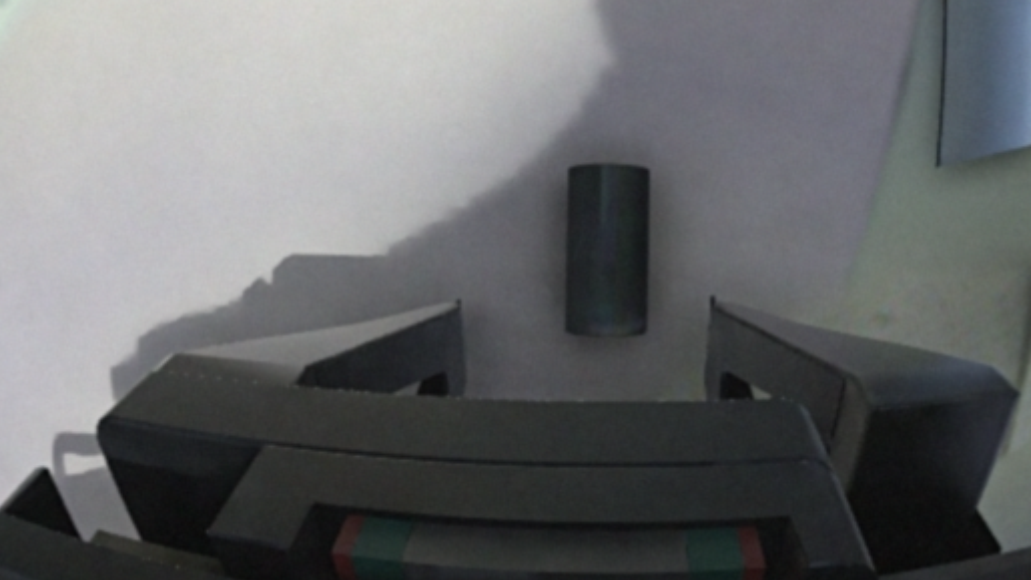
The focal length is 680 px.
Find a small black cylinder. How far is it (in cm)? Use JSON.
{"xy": [610, 193], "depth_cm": 13.9}
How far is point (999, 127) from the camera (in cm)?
15.5
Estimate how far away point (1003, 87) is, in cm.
15.6
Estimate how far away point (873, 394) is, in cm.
6.0
